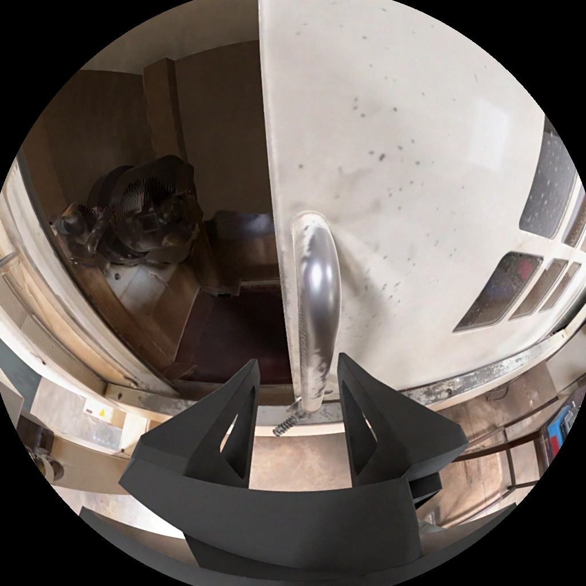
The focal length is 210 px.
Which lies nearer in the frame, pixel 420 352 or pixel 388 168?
pixel 388 168

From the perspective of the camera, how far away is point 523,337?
21.1 centimetres

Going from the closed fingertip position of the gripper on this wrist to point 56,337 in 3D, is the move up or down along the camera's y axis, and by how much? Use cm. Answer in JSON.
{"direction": "down", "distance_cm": 2.6}

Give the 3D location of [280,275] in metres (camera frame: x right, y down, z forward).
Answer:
(-0.006, -0.009, 0.109)

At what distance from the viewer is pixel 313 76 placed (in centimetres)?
4.5

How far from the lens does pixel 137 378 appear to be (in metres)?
0.253

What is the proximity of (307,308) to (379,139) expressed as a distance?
6.8 centimetres

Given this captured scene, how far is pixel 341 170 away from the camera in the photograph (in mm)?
71

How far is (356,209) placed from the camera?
0.269ft

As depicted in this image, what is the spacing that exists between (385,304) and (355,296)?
0.92 inches

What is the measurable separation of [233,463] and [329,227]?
0.116 meters

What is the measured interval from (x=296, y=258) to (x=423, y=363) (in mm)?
217

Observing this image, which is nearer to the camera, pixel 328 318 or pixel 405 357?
pixel 328 318

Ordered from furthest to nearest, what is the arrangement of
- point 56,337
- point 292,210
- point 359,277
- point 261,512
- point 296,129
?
point 56,337 → point 359,277 → point 292,210 → point 296,129 → point 261,512

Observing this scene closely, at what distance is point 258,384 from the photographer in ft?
0.358

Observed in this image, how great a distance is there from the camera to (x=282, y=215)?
0.085 meters

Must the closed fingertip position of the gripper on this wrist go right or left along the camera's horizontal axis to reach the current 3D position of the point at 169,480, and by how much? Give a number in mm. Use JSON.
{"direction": "left", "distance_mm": 31}

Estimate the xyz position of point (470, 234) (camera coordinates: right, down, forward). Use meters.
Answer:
(0.097, -0.032, 0.085)

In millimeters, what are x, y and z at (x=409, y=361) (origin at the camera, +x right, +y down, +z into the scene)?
(121, 71, 191)

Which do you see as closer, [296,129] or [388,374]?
[296,129]

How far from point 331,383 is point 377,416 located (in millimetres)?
176

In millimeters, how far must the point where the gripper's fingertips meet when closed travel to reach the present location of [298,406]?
139

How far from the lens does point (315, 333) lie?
0.067 m

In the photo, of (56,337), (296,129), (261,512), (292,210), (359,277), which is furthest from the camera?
(56,337)

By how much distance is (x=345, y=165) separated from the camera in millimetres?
69

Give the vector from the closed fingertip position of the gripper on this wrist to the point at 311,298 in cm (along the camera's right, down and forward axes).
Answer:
(0.3, -3.8, -4.8)

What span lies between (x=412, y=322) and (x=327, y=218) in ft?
0.347
